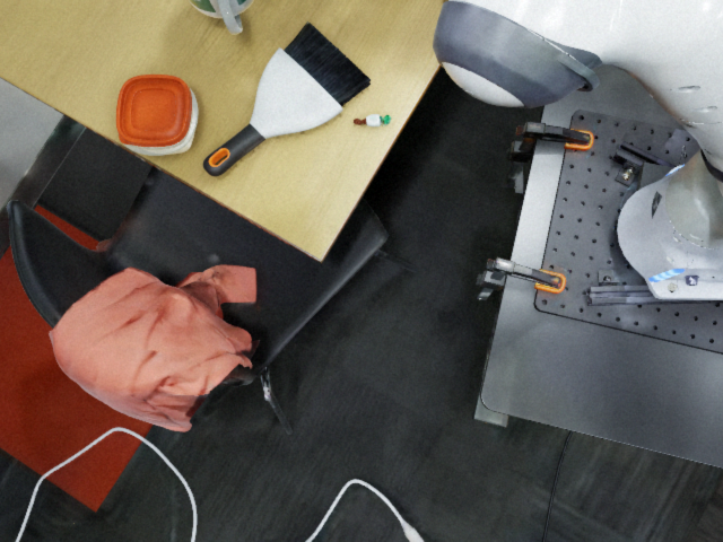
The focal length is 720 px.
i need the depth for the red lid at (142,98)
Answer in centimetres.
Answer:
around 109.1cm
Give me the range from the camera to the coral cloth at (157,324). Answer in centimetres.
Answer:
around 106.0cm
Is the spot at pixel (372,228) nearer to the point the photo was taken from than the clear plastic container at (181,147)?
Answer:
no
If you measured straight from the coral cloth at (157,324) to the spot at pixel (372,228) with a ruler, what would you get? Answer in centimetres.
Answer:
around 47.3cm
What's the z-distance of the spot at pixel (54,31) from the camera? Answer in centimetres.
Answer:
around 120.8cm
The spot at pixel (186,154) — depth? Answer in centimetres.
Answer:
around 115.8cm
